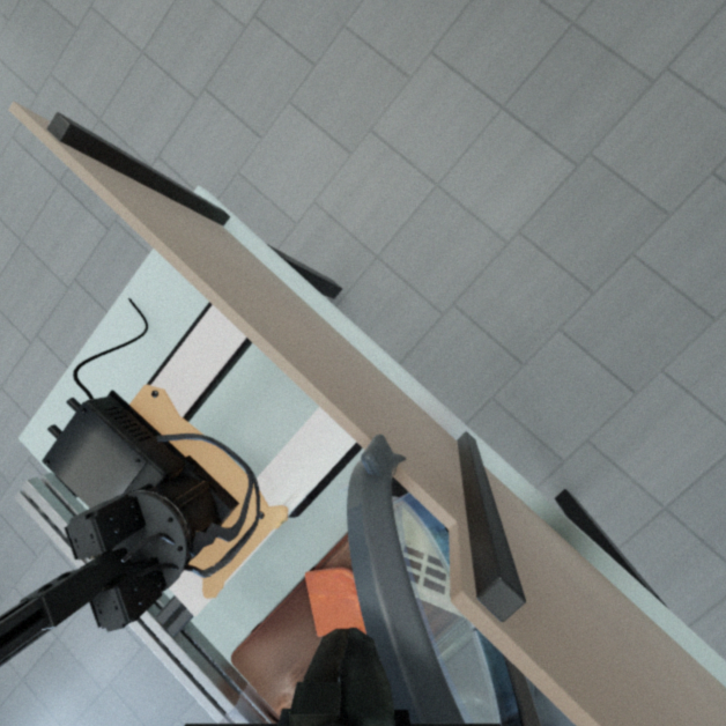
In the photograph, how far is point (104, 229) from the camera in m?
1.584

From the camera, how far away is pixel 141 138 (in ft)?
5.014

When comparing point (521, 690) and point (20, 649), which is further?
point (20, 649)

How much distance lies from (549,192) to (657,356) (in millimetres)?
608

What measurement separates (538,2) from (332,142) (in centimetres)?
75.6

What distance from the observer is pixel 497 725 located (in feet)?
0.403

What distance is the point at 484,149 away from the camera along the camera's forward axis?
127.7 cm

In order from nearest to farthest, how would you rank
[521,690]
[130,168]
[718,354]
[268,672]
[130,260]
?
1. [521,690]
2. [130,168]
3. [268,672]
4. [718,354]
5. [130,260]

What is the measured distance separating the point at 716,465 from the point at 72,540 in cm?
157.9

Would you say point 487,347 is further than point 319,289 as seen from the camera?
Yes

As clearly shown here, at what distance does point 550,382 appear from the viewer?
4.185ft

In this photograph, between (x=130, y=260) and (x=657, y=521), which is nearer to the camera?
(x=657, y=521)

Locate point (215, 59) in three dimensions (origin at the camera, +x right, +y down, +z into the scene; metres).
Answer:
(-0.540, -1.116, 1.449)

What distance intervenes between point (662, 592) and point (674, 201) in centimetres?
120.7

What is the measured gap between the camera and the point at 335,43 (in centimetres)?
135.7

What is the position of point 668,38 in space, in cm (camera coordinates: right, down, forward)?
(90.3, -95.7, 115.7)

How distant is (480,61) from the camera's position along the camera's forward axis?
126.6 centimetres

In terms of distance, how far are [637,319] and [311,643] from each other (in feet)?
4.101

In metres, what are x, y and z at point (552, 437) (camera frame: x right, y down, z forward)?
(0.617, 0.242, 1.284)

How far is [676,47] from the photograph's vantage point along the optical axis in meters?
1.155

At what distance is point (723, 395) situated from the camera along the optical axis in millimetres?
1179

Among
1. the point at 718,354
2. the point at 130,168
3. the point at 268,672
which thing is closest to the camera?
the point at 130,168

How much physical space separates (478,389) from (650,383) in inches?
20.23
